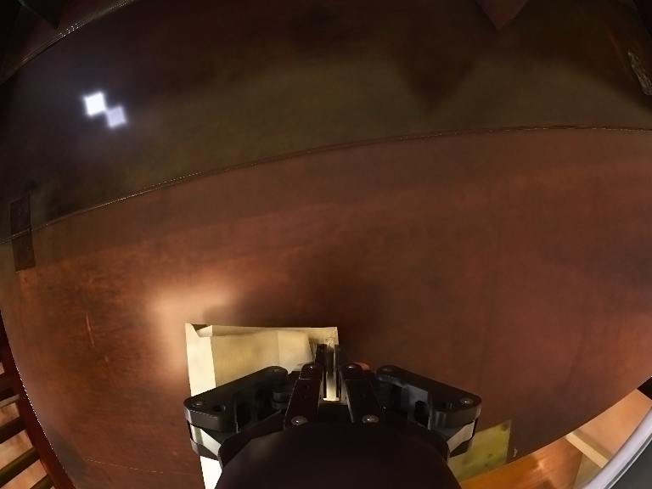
- the spot at (598, 323) ↔ the spot at (407, 452) distance (centimetres): 31.1
- the spot at (507, 112) camera range (centimetres): 21.9
- Euclidean the spot at (612, 190)–the spot at (485, 126) (centimetres): 17.0
- the spot at (612, 190) camera depth (centimetres): 22.4
- range to the spot at (452, 344) (centimetres): 22.6
